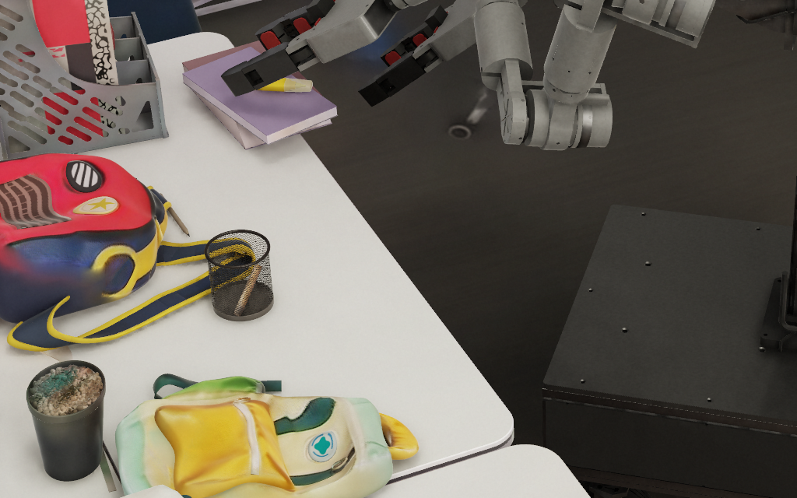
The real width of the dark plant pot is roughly 0.3 feet.
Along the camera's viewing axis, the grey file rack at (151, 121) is 11.2 feet out.
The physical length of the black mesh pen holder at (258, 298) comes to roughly 0.4 feet.
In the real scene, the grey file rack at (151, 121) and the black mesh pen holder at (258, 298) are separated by 1.7 feet, point to point.
